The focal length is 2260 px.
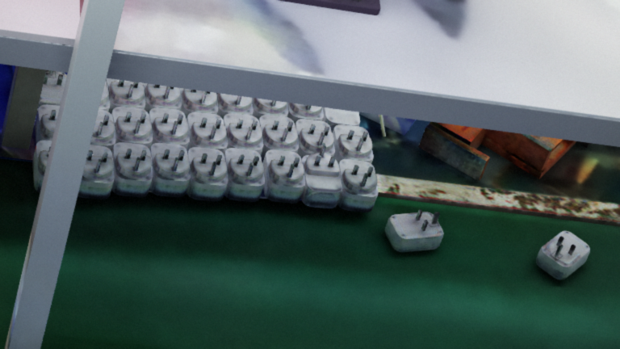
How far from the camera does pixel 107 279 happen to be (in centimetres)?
317.5

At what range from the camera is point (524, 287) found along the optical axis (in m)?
3.38

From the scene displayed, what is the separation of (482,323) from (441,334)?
7.5cm

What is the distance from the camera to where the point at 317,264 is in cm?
330.6

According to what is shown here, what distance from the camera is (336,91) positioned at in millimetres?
2754

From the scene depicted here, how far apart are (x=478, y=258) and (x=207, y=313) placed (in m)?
0.47

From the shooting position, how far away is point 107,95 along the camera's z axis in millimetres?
3381

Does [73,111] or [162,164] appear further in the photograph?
[162,164]

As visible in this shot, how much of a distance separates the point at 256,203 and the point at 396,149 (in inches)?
11.11

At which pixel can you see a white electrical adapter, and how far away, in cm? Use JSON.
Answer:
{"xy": [325, 191], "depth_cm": 335.9}

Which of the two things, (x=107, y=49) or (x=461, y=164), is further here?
(x=461, y=164)

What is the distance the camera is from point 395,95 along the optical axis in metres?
2.77

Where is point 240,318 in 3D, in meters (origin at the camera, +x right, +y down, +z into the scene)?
(-0.097, 0.203, 3.183)

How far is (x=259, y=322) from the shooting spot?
3187 millimetres

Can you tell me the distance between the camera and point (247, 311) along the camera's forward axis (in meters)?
3.20

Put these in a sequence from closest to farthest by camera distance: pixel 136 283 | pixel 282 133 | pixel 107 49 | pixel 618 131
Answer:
pixel 107 49, pixel 618 131, pixel 136 283, pixel 282 133

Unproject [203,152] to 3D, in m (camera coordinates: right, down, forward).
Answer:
(-0.158, -0.033, 3.356)

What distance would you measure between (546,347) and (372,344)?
0.888ft
